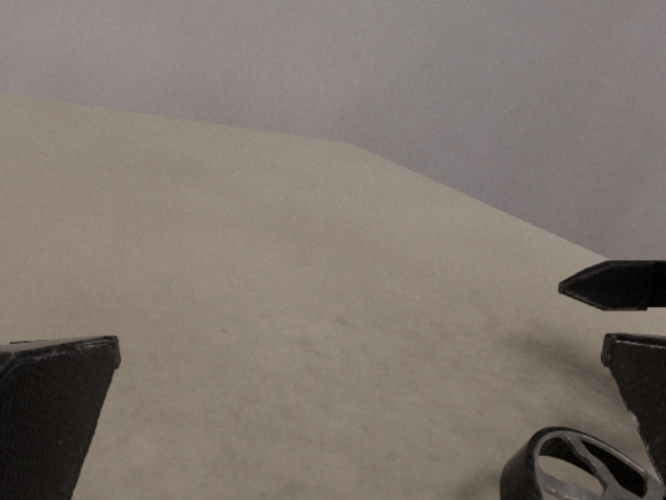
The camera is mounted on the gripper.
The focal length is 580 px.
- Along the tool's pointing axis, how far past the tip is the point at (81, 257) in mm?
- 214 millimetres.
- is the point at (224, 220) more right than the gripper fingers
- No.
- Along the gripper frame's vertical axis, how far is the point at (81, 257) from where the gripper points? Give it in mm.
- Down 56 millimetres.
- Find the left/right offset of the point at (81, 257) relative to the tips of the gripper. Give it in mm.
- Left 140 millimetres.
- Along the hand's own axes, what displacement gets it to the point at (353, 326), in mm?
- Right 11 millimetres, down 97 millimetres, forward 213 millimetres.
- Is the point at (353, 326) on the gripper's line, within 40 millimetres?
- No.
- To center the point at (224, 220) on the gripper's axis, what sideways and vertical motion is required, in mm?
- Left 82 millimetres, down 69 millimetres.
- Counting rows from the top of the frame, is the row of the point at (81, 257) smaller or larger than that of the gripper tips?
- Smaller.
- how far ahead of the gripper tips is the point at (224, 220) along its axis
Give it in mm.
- 340 millimetres.
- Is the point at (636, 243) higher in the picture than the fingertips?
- Yes.
